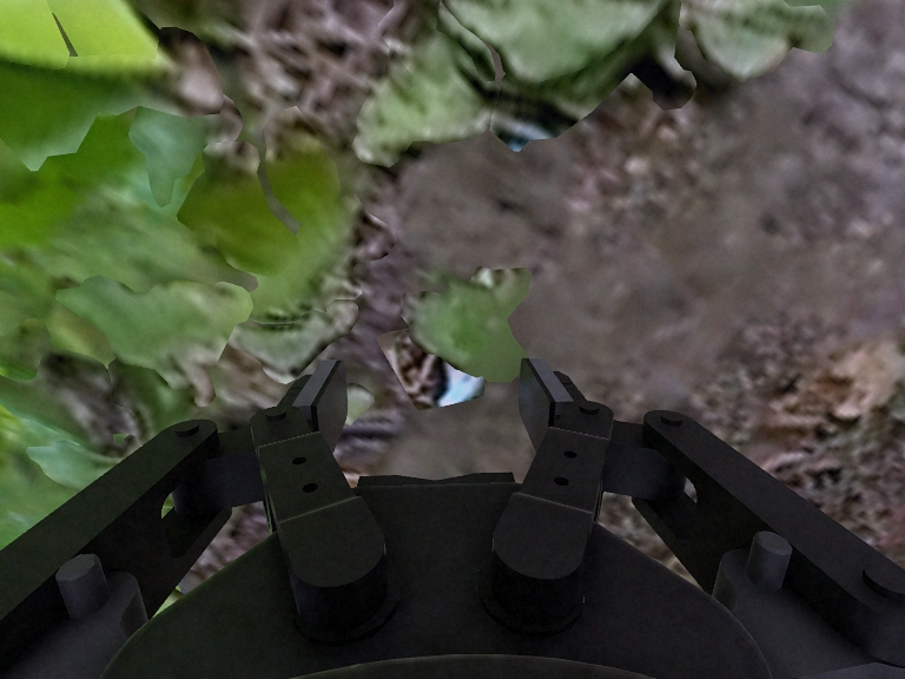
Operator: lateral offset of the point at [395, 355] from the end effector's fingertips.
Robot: 1.4 cm left
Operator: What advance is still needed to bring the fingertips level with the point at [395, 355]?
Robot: 1.4 cm
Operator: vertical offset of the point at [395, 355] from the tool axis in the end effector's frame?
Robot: 0.7 cm up
